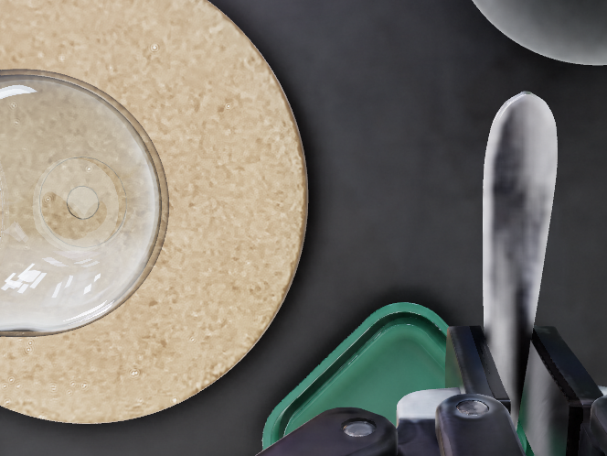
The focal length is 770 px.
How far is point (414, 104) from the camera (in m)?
0.296
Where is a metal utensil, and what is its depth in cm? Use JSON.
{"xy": [513, 210], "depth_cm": 14.4}
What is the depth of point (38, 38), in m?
0.298
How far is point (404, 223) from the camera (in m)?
0.300
